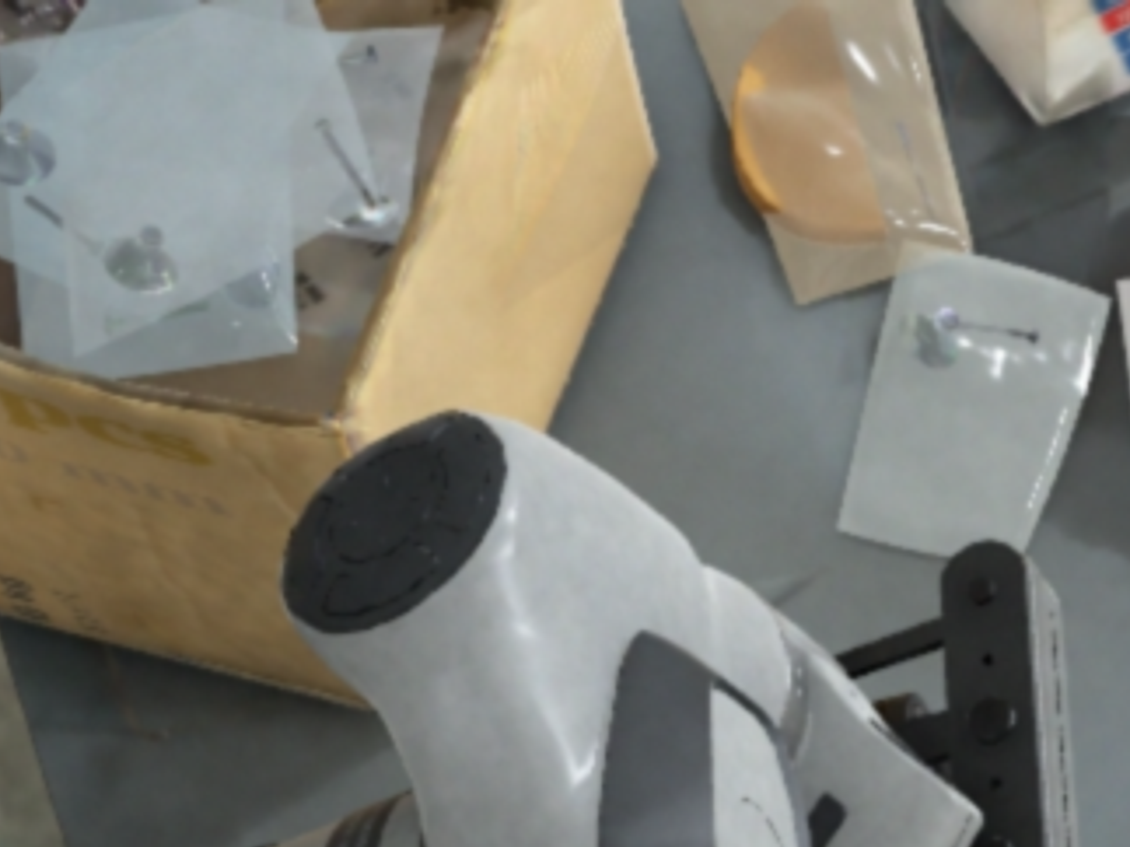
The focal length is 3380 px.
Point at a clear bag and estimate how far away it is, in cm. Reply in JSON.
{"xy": [981, 400], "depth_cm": 130.5}
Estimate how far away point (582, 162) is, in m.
1.260
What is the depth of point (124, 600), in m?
1.200
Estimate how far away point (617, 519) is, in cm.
87.6
